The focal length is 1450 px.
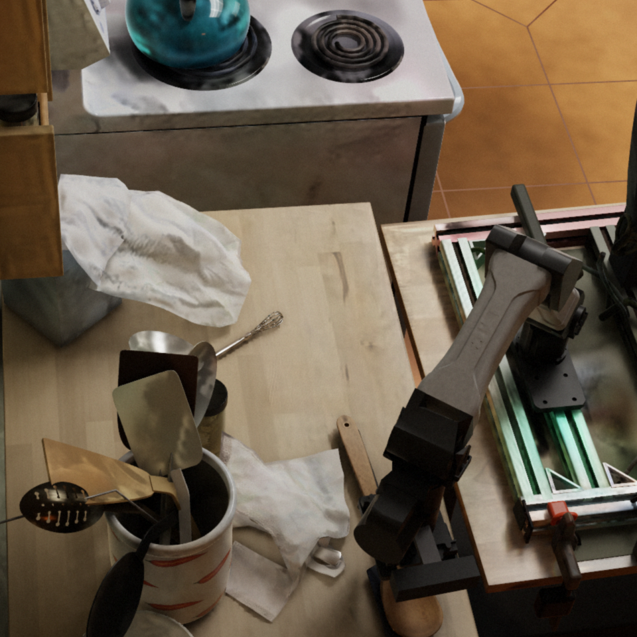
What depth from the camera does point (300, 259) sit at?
2028 mm

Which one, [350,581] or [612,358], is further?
[612,358]

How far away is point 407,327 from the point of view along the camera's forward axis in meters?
2.048

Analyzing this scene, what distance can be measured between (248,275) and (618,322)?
1.739ft

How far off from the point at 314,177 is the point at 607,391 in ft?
2.095

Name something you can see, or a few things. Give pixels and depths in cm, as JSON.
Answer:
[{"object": "golden-tan turner", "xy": [68, 456], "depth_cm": 152.0}, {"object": "metal turner", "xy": [155, 410], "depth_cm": 157.1}, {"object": "black spoon", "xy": [105, 608], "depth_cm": 146.0}, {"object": "slotted spoon", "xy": [28, 509], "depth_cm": 145.7}, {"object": "large white cloth", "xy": [210, 286], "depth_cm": 190.6}, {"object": "blue kettle", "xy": [158, 23], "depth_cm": 219.3}]

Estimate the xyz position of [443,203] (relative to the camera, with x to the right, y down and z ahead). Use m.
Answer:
(0.295, -0.272, 3.436)

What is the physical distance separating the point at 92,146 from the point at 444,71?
567mm

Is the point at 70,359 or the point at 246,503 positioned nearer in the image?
the point at 246,503

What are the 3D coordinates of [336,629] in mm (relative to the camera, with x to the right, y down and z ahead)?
(20, 355, 1660)

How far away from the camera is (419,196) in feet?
7.975

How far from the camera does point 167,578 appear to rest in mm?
1554

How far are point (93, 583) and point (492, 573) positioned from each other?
0.487 m

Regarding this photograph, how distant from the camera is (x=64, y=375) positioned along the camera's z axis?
1864 millimetres

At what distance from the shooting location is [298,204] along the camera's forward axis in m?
2.398

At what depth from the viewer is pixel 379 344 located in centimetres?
194.0

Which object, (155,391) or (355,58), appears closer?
(155,391)

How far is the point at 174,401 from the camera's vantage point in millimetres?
1568
